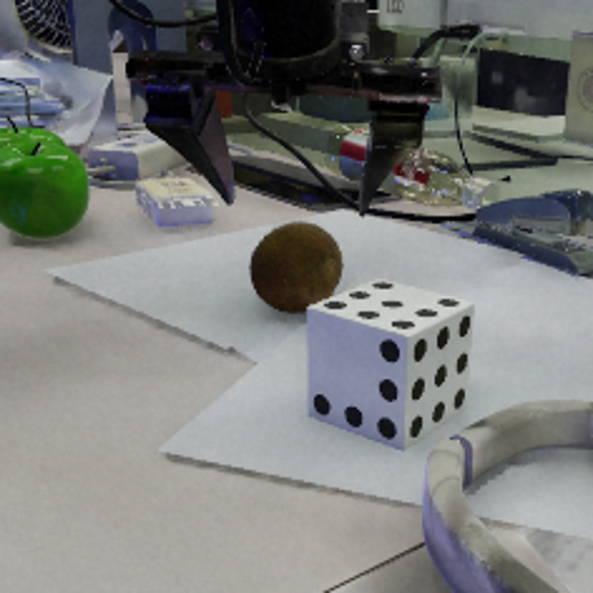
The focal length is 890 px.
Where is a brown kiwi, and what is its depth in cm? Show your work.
Location: (307, 255)
Edges: (264, 300), (330, 233)
Size in the image = sqrt((330 - 264)**2 + (300 - 233)**2) = 94 px
True size ~ 6.0 cm
Depth = focal length * true size / size in the image = 890 * 6.0 / 94 = 56.8 cm
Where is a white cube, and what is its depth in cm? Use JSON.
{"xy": [395, 373], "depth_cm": 39.7}
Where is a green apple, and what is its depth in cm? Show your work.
Location: (21, 202)
Edges: (35, 141), (35, 238)
Size in the image = 238 - 141 = 97 px
True size ~ 8.0 cm
Depth = focal length * true size / size in the image = 890 * 8.0 / 97 = 73.4 cm
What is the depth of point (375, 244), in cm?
73.4
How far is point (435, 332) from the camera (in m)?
0.406
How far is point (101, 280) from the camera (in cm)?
62.2
